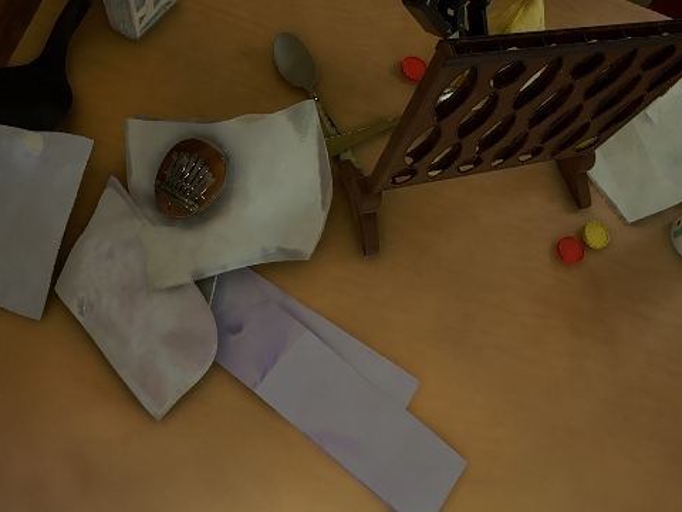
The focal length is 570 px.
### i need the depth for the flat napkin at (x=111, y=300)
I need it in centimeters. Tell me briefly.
About 47.6 centimeters.

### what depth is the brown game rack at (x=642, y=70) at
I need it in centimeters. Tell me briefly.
44.4 centimeters.

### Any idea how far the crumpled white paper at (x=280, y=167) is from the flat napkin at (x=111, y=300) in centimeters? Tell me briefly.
Roughly 17.9 centimeters.

